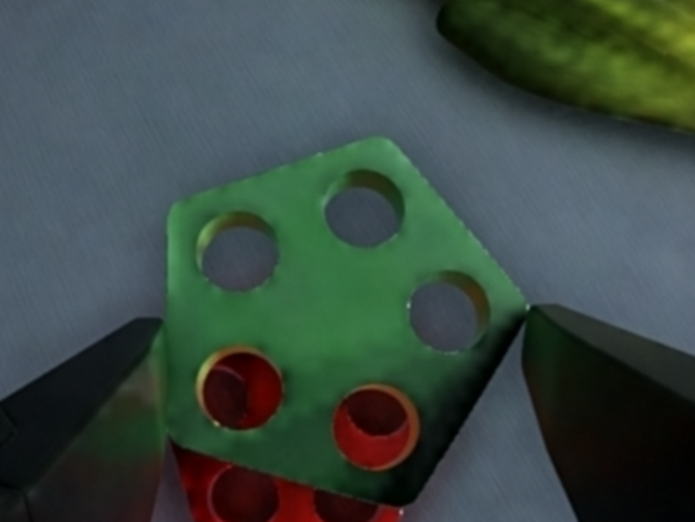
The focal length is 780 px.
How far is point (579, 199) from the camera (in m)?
0.16
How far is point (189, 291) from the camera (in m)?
0.11
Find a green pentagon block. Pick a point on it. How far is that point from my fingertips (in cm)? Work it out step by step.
Where the fingertips would meet: at (337, 350), depth ~ 10.8 cm
Green pentagon block: at (326, 285), depth ~ 10.8 cm
Forward = object depth - fingertip depth = 10.8 - 10.8 = 0.0 cm
Right of the fingertips ~ -0.2 cm
Down from the fingertips ~ -0.9 cm
Total distance = sqrt(forward**2 + right**2 + down**2) = sqrt(0.0**2 + (-0.2)**2 + (-0.9)**2) = 0.9 cm
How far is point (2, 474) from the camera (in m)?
0.06
